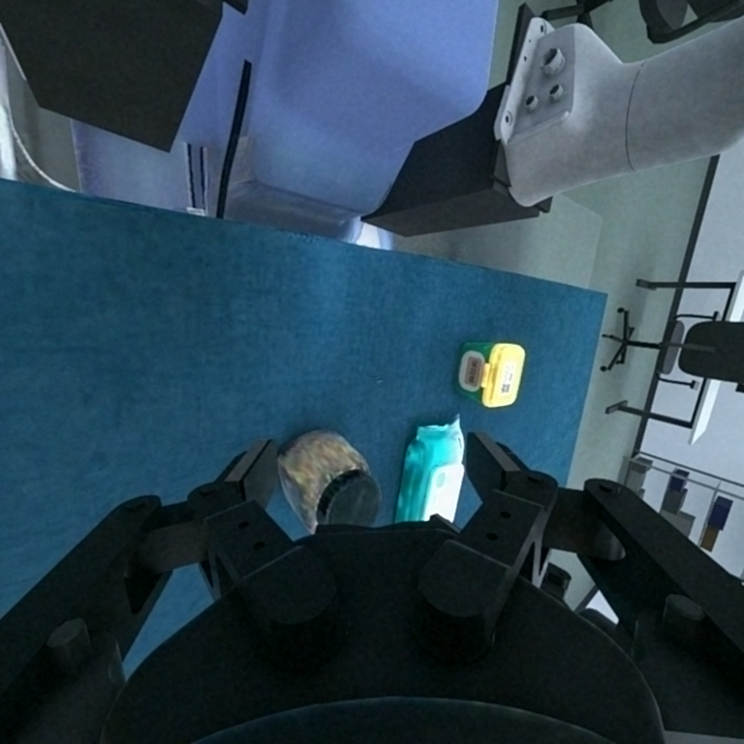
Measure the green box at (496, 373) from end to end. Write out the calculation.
Real size ≈ 9.1 cm
Edges: (458, 366), (520, 379)
Size in pixels = √((520 − 458)² + (379 − 366)²) = 63 px
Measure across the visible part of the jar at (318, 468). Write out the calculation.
Real size ≈ 8.4 cm
Edges: (288, 501), (345, 441)
Size in pixels = √((345 − 288)² + (501 − 441)²) = 83 px
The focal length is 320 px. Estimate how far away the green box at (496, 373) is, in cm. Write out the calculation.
Distance from the camera = focal length × real size ÷ size in pixels = 320 × 9.1 ÷ 63 = 46.2 cm
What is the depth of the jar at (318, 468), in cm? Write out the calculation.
Distance from the camera = focal length × real size ÷ size in pixels = 320 × 8.4 ÷ 83 = 32.4 cm
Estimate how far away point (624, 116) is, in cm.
35.6
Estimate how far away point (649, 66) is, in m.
0.340
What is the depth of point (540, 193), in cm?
47.2
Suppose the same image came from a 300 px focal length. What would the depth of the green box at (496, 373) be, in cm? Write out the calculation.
Distance from the camera = focal length × real size ÷ size in pixels = 300 × 9.1 ÷ 63 = 43.3 cm
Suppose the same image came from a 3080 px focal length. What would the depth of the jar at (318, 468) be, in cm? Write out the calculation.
Distance from the camera = focal length × real size ÷ size in pixels = 3080 × 8.4 ÷ 83 = 311.7 cm
